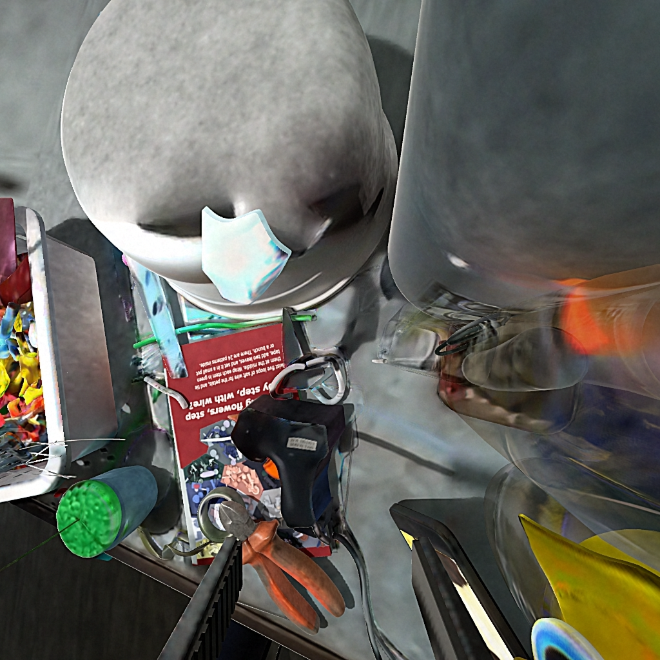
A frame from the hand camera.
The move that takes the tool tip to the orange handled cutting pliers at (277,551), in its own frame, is 2.0 inches to the left, 4.6 inches down and 4.4 inches forward.
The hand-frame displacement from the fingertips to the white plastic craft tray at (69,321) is 11.9 inches to the left, 4.2 inches up and 6.6 inches forward.
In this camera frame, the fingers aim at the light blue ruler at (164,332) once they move up.
